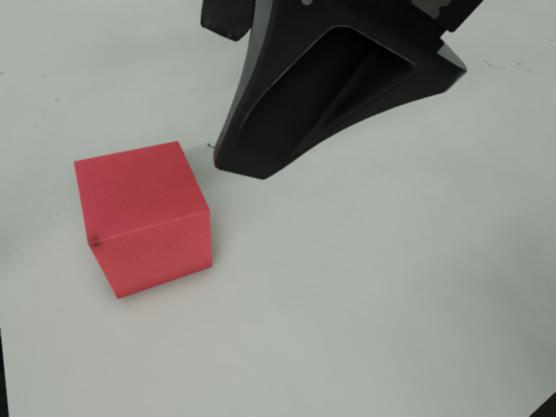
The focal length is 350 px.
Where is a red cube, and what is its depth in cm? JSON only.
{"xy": [154, 198], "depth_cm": 15.8}
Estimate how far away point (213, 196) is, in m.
0.228
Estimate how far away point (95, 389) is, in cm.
15.1
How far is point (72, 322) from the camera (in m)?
0.168
